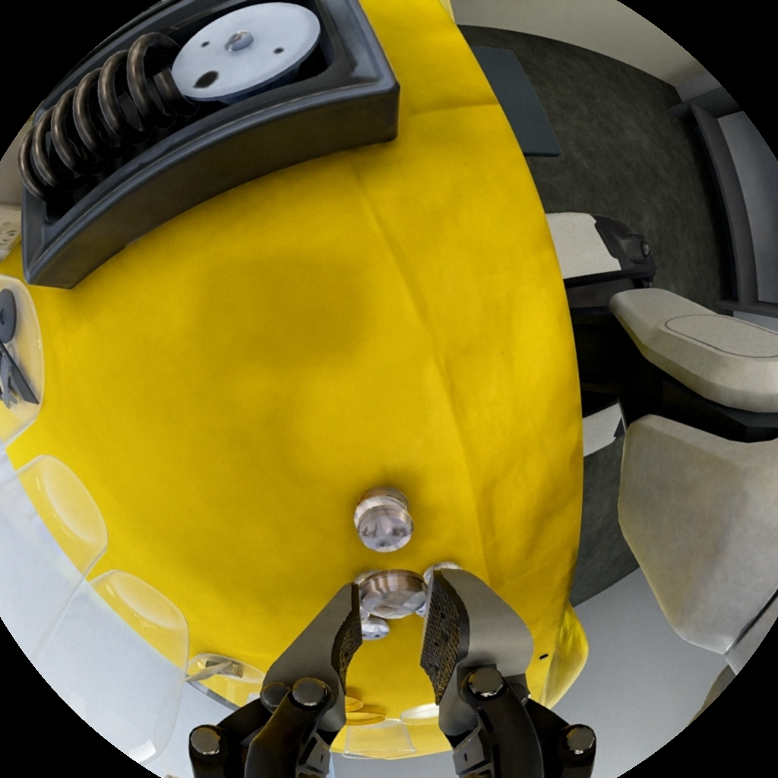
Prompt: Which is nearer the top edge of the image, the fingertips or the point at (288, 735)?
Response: The fingertips are closer to the top edge than the point at (288, 735).

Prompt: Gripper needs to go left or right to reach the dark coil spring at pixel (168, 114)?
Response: It's left for the dark coil spring at pixel (168, 114).

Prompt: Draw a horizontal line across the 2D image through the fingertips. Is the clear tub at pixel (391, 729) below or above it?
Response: In the 2D image, the clear tub at pixel (391, 729) is below the fingertips.

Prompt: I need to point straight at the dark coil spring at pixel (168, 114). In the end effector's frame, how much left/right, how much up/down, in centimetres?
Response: The in-plane displacement from the gripper axis to the dark coil spring at pixel (168, 114) amounts to 10.1 centimetres to the left and 19.7 centimetres up.

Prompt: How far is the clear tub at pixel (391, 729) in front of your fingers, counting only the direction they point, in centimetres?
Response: Approximately 2.7 centimetres.

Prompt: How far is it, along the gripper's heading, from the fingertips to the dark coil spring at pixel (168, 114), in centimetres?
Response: I'd say 2.9 centimetres.

